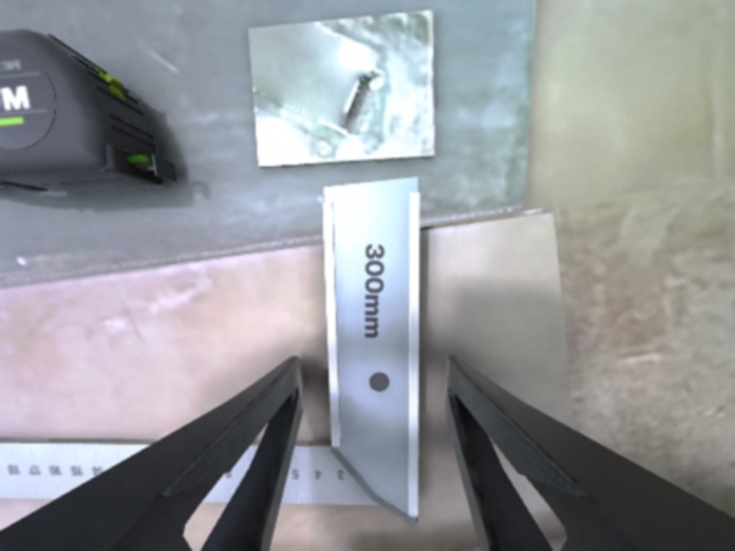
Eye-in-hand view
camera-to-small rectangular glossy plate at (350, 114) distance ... 13.2 cm
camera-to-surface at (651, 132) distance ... 13.7 cm
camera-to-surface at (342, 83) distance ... 13.1 cm
